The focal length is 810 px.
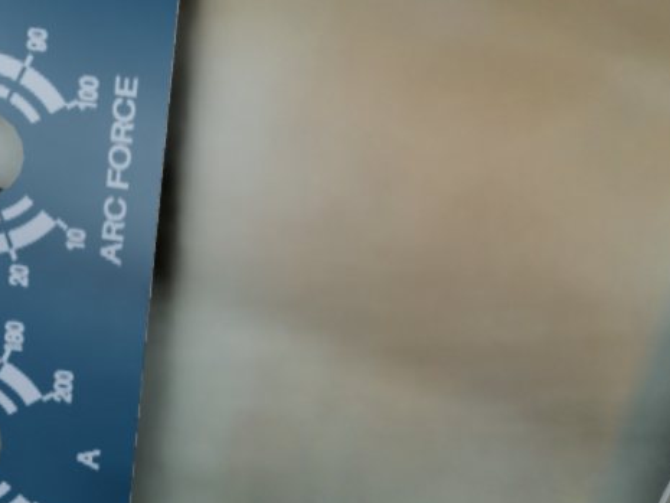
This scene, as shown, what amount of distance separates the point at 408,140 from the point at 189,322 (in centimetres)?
3.0

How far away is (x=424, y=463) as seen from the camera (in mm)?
90

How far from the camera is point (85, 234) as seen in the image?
8.8 cm

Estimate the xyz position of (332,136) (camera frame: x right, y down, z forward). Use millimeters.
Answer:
(0, -12, 85)

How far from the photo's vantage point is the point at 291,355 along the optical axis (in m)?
0.09

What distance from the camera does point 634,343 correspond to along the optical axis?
0.08m

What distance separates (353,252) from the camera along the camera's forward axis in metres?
0.09

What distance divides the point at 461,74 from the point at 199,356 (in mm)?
41

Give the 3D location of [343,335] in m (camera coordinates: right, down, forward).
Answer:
(0.001, 0.009, 0.089)

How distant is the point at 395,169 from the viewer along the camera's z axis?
0.08 meters

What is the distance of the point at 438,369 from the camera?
8.8cm

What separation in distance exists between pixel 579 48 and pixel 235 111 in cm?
3.6

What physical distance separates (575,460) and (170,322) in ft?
0.15

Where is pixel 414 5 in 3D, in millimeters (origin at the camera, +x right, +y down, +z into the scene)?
(8, -25, 80)

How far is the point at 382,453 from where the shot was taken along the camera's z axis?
0.298ft

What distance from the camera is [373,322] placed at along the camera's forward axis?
88 mm

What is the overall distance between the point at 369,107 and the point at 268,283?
0.02 meters
